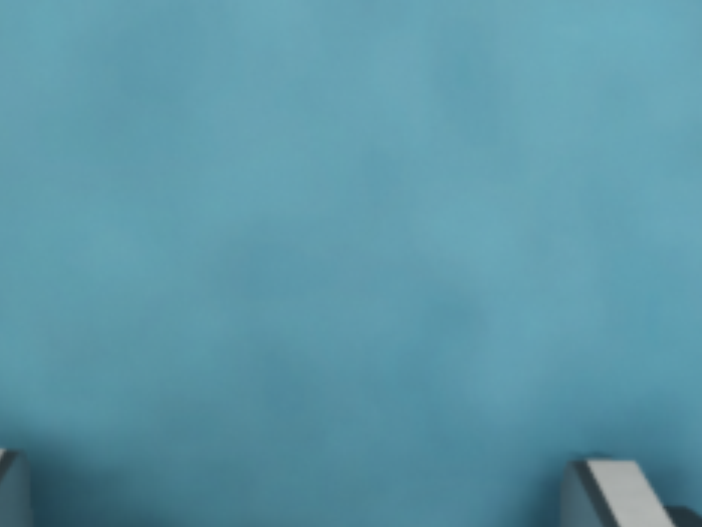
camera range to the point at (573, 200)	0.15 metres.
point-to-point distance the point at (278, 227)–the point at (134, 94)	0.02 metres.
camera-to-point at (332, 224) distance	0.15 metres.
